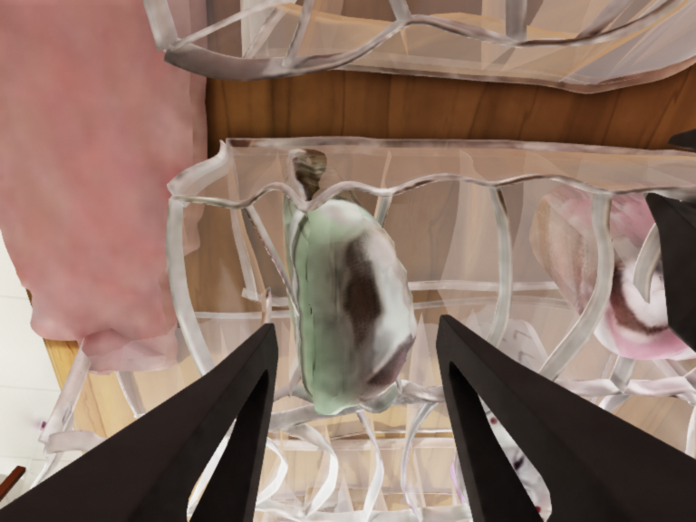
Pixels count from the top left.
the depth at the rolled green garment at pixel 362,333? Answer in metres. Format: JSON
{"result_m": 0.112}
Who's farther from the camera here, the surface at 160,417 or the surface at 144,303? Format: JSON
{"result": "surface at 144,303"}
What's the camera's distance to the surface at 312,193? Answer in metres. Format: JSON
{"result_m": 0.114}
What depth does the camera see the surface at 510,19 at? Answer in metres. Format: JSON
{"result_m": 0.092}
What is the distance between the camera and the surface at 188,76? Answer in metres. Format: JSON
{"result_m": 0.150}
